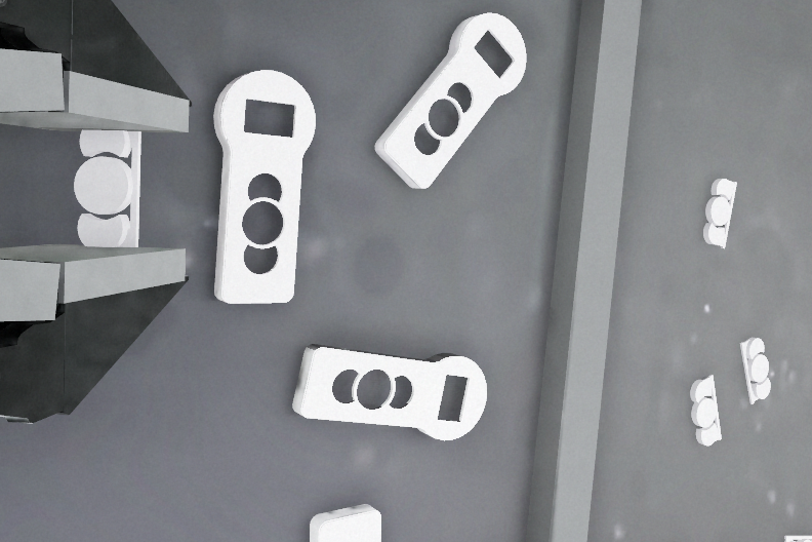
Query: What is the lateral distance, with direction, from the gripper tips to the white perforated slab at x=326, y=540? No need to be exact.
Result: 2 cm right
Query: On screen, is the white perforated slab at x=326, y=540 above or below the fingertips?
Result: below
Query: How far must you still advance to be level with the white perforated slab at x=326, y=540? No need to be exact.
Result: 7 cm
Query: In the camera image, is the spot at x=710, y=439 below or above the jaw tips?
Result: below
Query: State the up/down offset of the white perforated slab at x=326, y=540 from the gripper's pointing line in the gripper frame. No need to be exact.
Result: 9 cm down
